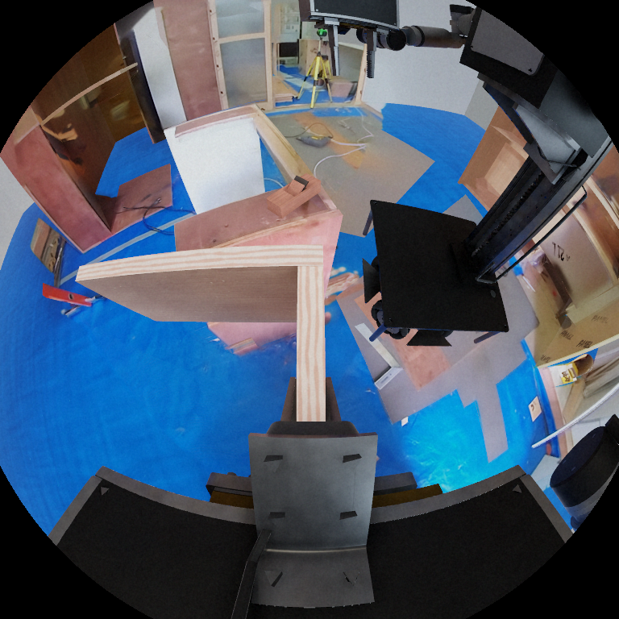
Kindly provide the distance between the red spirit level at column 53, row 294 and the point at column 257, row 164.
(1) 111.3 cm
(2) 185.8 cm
(1) 111.3 cm
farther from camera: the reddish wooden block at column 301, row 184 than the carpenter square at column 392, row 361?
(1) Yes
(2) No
(2) No
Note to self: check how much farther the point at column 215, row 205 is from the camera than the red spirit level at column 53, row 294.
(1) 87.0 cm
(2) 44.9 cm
(2) 44.9 cm
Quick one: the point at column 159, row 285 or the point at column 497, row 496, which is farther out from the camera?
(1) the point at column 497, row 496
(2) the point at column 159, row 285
(2) the point at column 159, row 285
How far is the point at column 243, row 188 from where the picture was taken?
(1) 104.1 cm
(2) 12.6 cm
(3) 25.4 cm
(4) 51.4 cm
(1) 104.1 cm
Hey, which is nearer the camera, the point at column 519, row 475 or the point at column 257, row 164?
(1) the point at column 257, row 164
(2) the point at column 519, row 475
(2) the point at column 519, row 475
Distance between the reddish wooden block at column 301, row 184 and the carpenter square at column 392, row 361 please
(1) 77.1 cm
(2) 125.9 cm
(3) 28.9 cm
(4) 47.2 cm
(1) 77.1 cm
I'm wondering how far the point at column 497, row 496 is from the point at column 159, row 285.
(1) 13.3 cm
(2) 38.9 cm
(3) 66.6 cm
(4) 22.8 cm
(4) 22.8 cm
